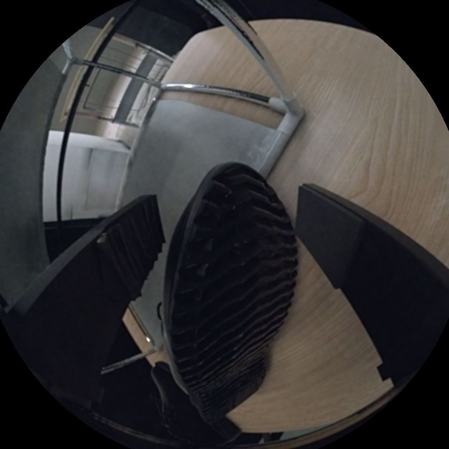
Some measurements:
EE-frame vertical error pixel [386, 142]	5.7 centimeters up.
pixel [208, 168] forward distance from tips along the tool axis	9.5 centimeters.
pixel [386, 142] offset from gripper (L/R)	12.1 centimeters to the right.
required lateral move for pixel [176, 125]	Left.
approach-axis distance from fingertips to pixel [176, 125]	15.9 centimeters.
pixel [208, 168] L/R of the jaws	Left.
TCP to pixel [386, 142] along tool axis	1.2 centimeters.
